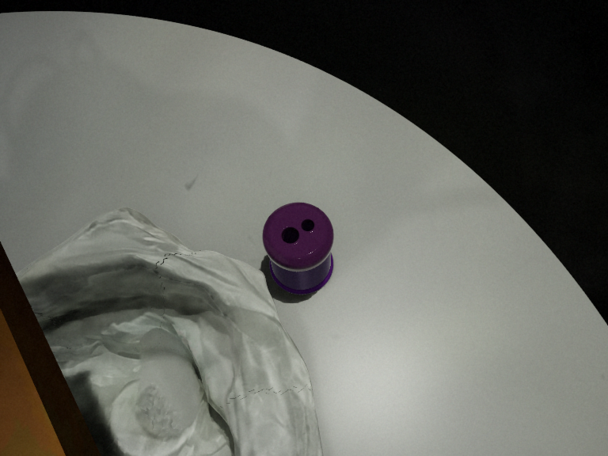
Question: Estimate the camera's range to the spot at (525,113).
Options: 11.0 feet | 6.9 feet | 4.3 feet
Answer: 4.3 feet

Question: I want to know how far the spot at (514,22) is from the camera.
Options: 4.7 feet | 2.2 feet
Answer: 4.7 feet

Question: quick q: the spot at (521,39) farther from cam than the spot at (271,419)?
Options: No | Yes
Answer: Yes

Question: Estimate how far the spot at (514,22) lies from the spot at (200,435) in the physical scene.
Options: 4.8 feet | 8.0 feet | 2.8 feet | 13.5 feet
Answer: 4.8 feet

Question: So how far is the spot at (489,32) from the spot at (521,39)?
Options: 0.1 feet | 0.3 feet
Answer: 0.3 feet

